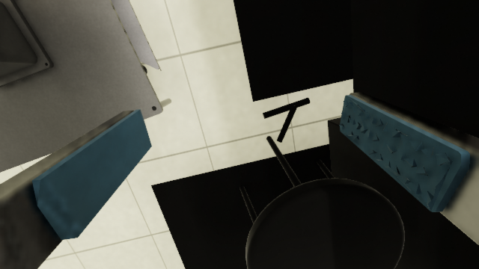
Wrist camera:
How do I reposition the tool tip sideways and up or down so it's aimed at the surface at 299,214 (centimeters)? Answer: right 14.5cm and down 34.2cm
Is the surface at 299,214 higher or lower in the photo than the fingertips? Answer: lower
